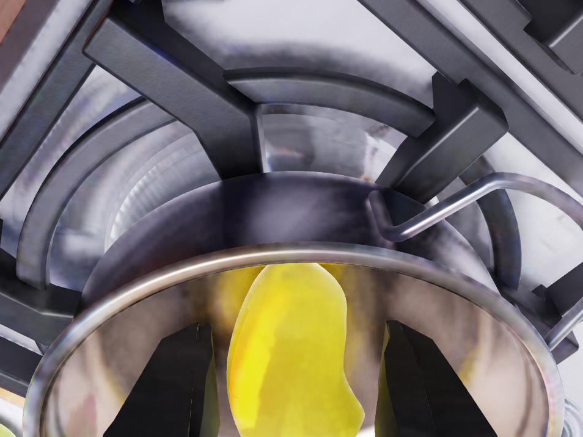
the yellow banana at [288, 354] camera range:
4.5 inches
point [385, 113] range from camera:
4.7 inches
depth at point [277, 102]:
4.6 inches
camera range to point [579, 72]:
4.3 inches
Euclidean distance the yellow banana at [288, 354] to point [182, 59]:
2.1 inches
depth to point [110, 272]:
4.1 inches
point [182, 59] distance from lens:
4.2 inches
